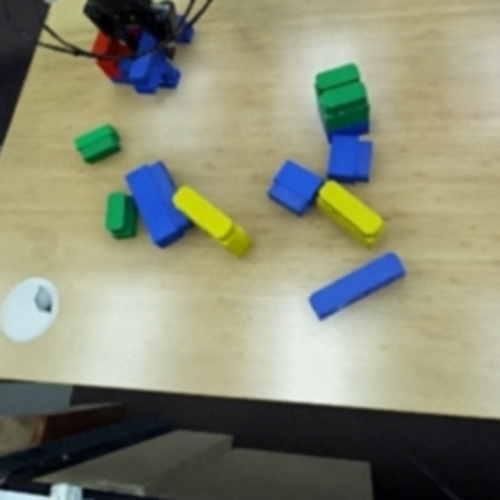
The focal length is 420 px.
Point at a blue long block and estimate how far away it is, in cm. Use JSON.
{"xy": [364, 276], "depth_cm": 53.0}
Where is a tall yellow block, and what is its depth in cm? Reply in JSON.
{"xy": [232, 235], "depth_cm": 54.0}
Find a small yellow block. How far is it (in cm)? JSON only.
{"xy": [356, 216], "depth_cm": 54.1}
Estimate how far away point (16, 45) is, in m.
1.999
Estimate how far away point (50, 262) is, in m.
0.656
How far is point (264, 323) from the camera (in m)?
0.568
